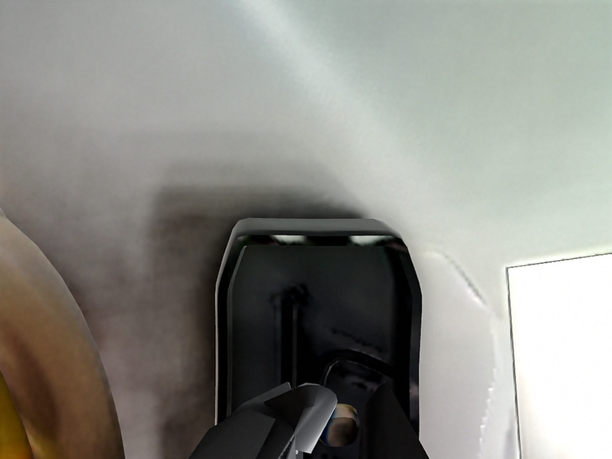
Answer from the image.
How far back from the lens is the surface at (372, 427)? Roughly is fine. Answer: 4 inches
Is distance camera to the surface at (587, 450) smaller than 8.4 inches? Answer: yes
What distance separates the surface at (0, 297) from the camera? Roughly is fine. Answer: 4 inches
